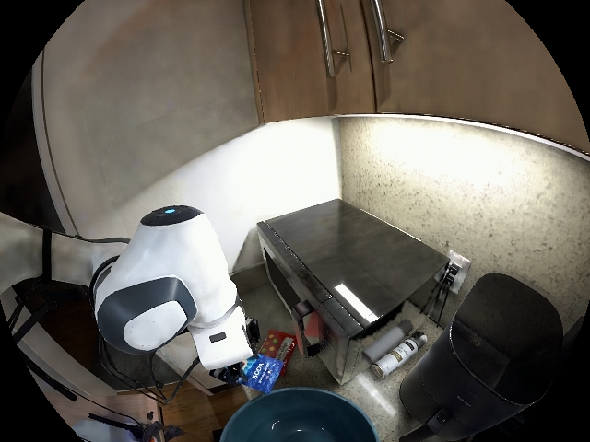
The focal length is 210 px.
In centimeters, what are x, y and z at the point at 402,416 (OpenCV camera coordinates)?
(25.8, 47.1, 30.0)

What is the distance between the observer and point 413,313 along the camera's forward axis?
0.403m

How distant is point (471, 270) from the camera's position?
391mm

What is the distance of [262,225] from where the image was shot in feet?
2.150

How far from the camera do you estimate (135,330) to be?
13.3cm

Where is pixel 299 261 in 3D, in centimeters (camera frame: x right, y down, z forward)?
(1.0, 9.2, 47.8)

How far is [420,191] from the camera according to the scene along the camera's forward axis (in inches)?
19.35

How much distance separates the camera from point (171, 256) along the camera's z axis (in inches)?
6.77

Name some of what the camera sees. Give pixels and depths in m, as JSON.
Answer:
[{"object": "white can", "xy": [385, 367], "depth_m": 0.399}, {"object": "black air fryer", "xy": [471, 352], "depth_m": 0.191}]

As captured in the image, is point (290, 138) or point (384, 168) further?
point (290, 138)

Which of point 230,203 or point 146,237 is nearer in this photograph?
point 146,237

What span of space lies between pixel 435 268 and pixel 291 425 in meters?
0.493

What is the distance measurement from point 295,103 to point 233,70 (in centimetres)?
29.1

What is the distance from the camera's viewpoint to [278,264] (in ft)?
1.743

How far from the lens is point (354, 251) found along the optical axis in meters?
0.482

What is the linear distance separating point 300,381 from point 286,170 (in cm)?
64.1

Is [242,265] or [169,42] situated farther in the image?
[242,265]

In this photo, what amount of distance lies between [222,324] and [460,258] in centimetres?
54.5
